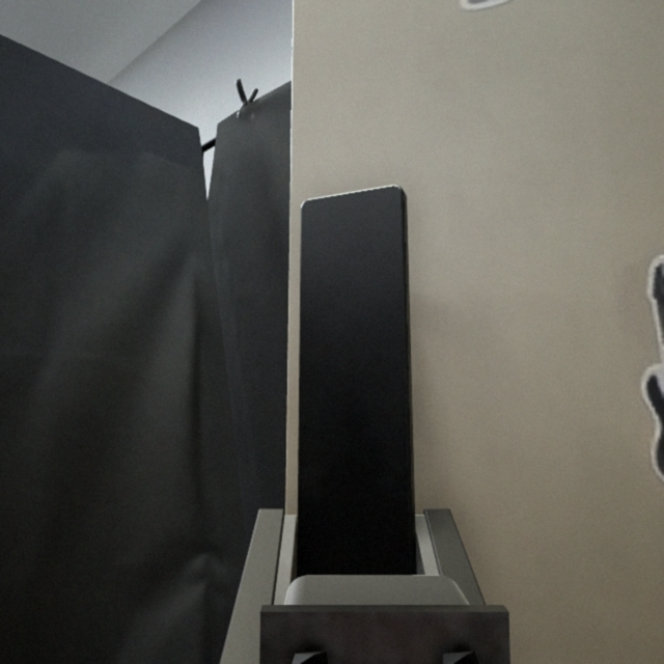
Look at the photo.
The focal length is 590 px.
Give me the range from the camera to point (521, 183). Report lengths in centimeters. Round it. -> 18 centimetres.
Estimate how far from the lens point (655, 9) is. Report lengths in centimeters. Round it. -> 17 centimetres.
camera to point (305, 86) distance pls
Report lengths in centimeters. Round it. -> 21 centimetres.
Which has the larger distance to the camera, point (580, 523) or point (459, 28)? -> Point (459, 28).
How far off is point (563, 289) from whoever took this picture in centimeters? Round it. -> 17 centimetres.
